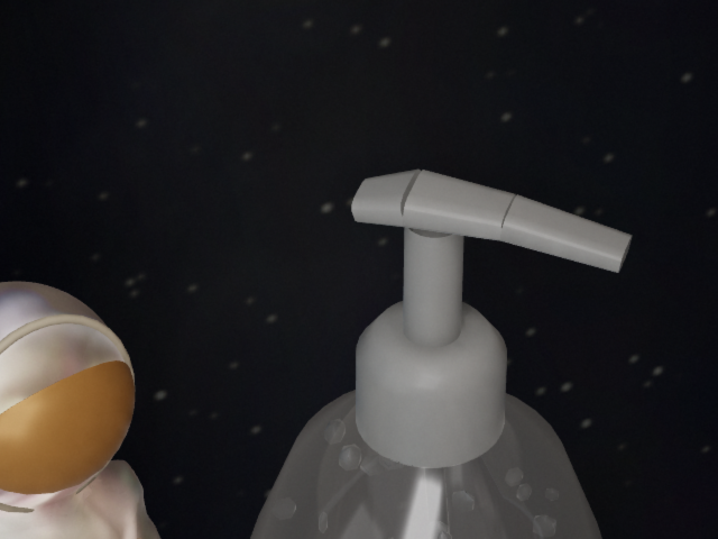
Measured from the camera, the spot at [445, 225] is 68.0 cm away.
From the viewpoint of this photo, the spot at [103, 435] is 51.8 cm away.
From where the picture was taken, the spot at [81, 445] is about 51.5 cm away.
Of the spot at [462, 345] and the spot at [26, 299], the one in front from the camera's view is the spot at [26, 299].
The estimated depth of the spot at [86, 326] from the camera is 52.1 cm.
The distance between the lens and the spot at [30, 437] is 51.1 cm.
